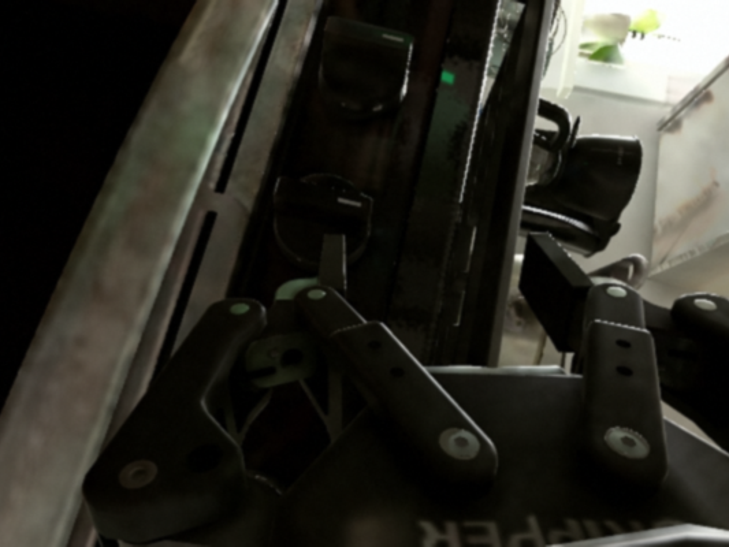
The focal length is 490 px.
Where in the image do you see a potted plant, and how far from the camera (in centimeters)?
[603,29], 113.8 centimeters

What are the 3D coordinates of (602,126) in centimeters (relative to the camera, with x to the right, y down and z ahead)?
(52.1, -32.3, 110.1)

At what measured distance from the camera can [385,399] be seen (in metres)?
0.084

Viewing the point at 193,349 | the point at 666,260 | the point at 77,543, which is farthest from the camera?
the point at 666,260

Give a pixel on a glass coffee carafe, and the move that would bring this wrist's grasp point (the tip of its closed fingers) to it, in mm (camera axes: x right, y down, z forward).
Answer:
(539, 160), offset (256, -173, 624)

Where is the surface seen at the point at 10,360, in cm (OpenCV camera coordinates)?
(-18.4, 4.5, 24.9)

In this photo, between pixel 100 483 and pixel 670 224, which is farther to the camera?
pixel 670 224

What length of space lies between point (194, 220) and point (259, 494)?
211 millimetres

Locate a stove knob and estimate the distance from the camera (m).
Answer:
(296, 229), 0.250 m

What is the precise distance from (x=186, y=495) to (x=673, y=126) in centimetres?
123.0

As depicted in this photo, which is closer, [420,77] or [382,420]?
[382,420]

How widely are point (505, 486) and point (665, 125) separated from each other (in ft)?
4.033

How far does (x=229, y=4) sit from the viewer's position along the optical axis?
27.0cm

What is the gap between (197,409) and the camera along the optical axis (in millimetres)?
86

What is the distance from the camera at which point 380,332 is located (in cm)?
10.0

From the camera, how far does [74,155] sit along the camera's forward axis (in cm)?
28.2

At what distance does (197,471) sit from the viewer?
0.080 m

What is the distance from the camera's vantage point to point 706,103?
3.110ft

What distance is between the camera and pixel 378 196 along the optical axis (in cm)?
28.0

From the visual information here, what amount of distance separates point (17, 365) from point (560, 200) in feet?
2.555
